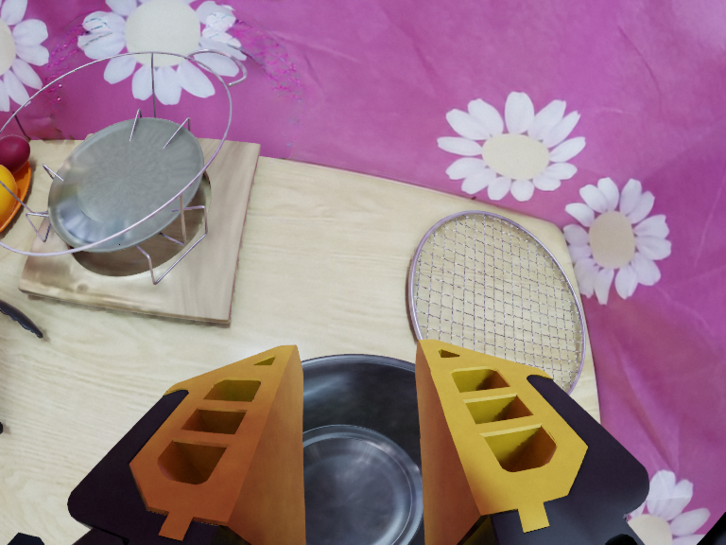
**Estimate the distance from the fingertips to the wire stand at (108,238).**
Around 164 millimeters

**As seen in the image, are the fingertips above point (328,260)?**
No

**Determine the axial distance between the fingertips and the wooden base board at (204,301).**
Around 146 millimeters

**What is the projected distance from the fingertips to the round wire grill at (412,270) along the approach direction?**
Around 227 millimeters

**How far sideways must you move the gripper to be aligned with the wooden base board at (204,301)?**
128 millimeters to the left

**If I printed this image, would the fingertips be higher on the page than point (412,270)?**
No

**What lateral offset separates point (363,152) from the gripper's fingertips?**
10 millimeters to the right

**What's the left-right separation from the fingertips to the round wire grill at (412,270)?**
58 millimeters to the right

